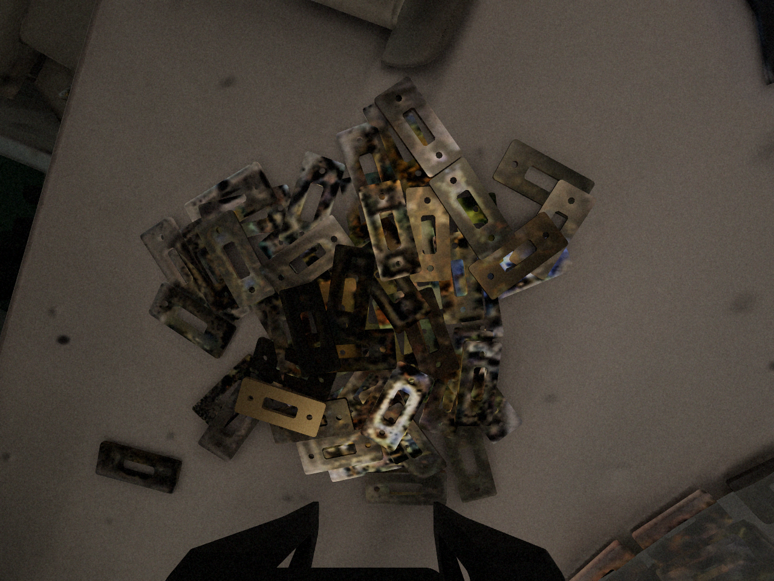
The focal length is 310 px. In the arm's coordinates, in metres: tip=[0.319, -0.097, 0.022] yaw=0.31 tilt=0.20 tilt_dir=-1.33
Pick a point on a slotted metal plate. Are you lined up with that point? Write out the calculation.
Slotted metal plate: pixel (419, 499)
Where the gripper would land: (378, 478)
Error right in the image ≈ 0.023 m
Error up in the image ≈ -0.013 m
Image right, in the arm's axes = (cos(yaw), sin(yaw)) = (cos(0.31), sin(0.31)) = (0.952, 0.305)
Image up, in the arm's axes = (-sin(yaw), cos(yaw)) = (-0.305, 0.952)
Move = error right × image right + error up × image up = 0.023 × (0.952, 0.305) + (-0.013) × (-0.305, 0.952) = (0.026, -0.005) m
New position = tip + move = (0.319, -0.097) + (0.026, -0.005) = (0.345, -0.102) m
Distance to move = √(0.026² + (-0.005)²) = 0.026 m
Lined up (within 0.02 m)? 0.026 ≥ 0.02, so no
